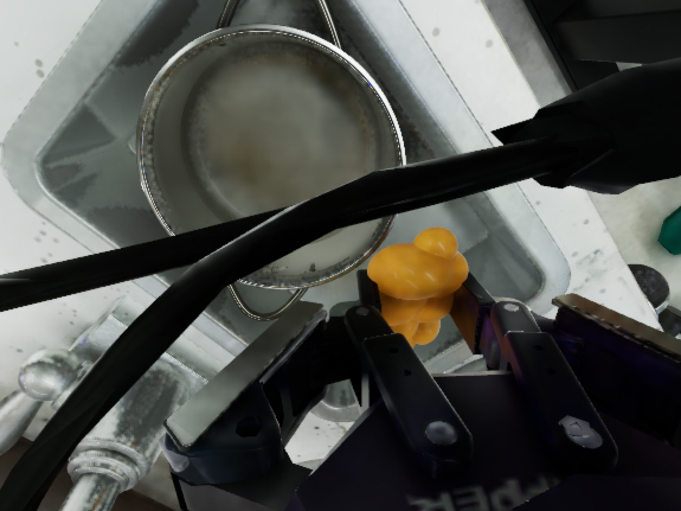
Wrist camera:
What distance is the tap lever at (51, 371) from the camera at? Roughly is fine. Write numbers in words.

eighteen centimetres

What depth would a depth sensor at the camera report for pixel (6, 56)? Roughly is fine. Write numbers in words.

sixteen centimetres

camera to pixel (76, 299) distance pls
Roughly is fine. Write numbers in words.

twenty-one centimetres

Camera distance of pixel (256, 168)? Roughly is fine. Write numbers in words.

twenty-four centimetres

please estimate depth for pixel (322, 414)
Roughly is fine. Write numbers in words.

twenty-six centimetres

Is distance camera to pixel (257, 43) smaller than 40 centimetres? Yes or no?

yes

